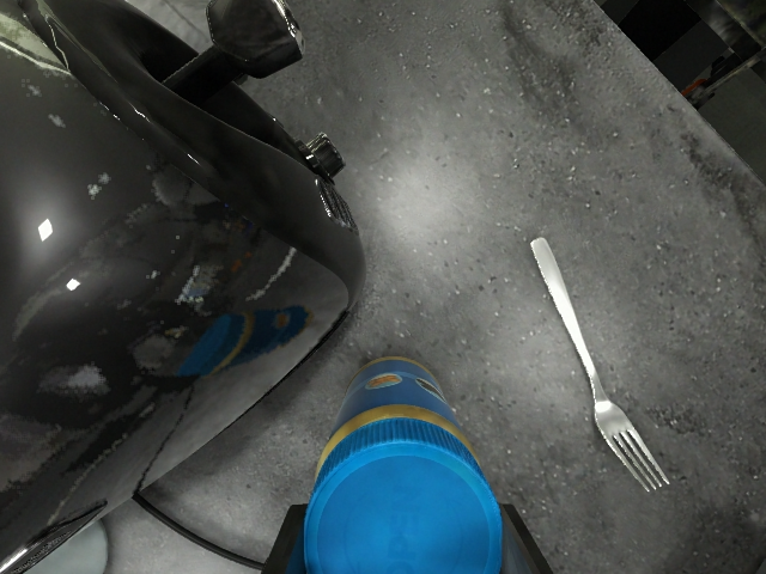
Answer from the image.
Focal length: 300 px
the black toaster cord left or right of hand: left
TCP correction for the peanut butter jar near <370, 403>: 1.3 cm to the left / 3.7 cm up
L/R offset from the fingertips to the silver fork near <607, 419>: 16.1 cm to the right
axial distance tip to the peanut butter jar near <370, 403>: 1.9 cm
